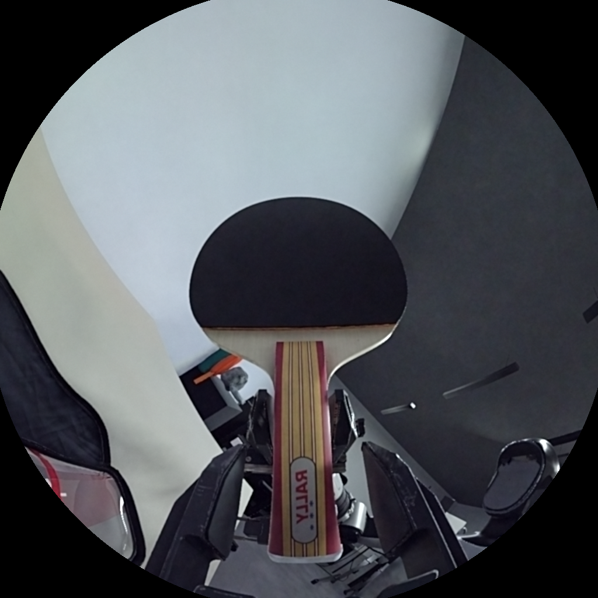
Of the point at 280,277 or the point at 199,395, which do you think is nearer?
the point at 280,277

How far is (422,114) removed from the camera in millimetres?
887

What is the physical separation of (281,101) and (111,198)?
603mm

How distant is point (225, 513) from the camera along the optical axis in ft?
0.135

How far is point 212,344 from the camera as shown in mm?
1329

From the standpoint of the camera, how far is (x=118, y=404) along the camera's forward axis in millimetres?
240

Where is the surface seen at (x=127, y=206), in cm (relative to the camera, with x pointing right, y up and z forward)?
(-50.0, 26.9, 44.2)

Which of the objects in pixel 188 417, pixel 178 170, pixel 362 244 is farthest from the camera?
pixel 188 417

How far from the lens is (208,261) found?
0.137 metres

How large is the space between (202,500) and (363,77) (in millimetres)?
1144

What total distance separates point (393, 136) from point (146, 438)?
1.627 m

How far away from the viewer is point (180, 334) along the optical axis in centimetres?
102.9

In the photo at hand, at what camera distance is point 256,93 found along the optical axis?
42.7 cm

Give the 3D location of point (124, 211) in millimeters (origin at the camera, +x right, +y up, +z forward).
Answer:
(-511, 256, 447)

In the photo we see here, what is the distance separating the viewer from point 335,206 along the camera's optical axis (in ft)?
0.600

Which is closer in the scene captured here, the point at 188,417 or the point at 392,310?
the point at 392,310

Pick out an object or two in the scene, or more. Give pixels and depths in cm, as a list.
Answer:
- table tennis paddle (278, 296): 11.8 cm

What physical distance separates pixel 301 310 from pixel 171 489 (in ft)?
1.233
